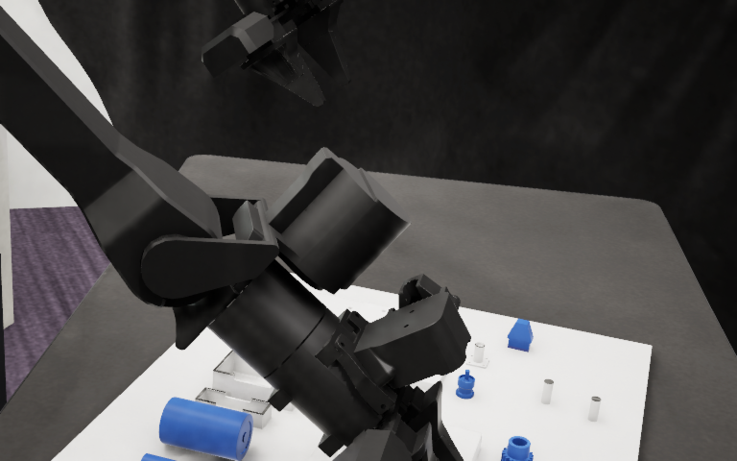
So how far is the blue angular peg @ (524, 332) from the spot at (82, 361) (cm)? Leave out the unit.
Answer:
37.3
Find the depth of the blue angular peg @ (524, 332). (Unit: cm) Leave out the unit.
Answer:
95.0
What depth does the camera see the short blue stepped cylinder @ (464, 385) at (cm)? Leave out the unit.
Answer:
86.8
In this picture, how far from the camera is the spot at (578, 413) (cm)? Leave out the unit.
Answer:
86.6
